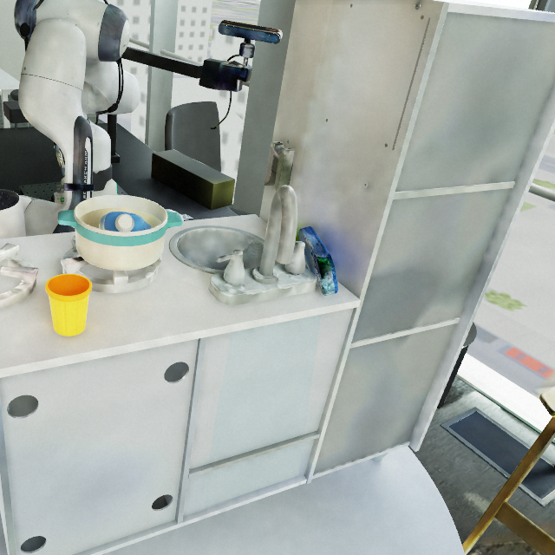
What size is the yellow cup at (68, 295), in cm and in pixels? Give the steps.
Physical size ≈ 7.2 cm
Edges: (68, 274), (68, 336)
Size in the image = 336 - 274 = 62 px
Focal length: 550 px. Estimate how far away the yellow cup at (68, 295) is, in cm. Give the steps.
Distance from the camera = focal length · physical size / size in the image = 550 · 7.2 / 62 = 63.9 cm
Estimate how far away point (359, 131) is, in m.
0.734
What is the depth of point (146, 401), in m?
0.705
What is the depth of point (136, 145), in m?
2.227
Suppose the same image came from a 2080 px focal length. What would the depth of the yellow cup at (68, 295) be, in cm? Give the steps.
Distance from the camera = focal length · physical size / size in the image = 2080 · 7.2 / 62 = 241.5 cm
